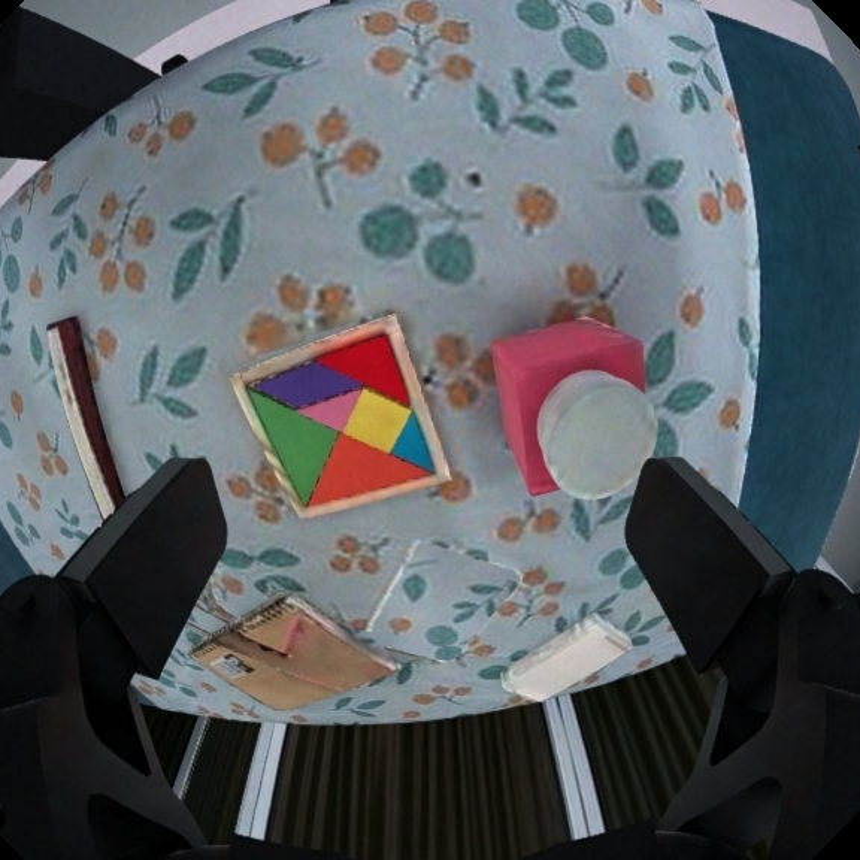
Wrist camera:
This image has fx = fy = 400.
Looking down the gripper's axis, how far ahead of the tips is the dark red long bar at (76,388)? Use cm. 16.1cm
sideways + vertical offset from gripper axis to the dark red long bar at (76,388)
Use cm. left: 27.3cm / down: 2.5cm
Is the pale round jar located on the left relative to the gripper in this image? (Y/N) N
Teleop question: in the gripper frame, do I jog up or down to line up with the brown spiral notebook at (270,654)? down
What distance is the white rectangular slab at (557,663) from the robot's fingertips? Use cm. 39.6cm
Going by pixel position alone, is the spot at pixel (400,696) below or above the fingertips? below
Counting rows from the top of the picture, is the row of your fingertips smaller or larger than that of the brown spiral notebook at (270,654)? smaller
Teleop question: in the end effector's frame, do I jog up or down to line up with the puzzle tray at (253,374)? down
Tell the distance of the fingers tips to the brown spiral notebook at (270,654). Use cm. 39.8cm
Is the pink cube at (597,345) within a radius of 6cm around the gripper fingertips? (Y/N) N
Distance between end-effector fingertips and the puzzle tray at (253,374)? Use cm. 20.2cm
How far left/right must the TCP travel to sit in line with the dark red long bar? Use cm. left: 27.3cm
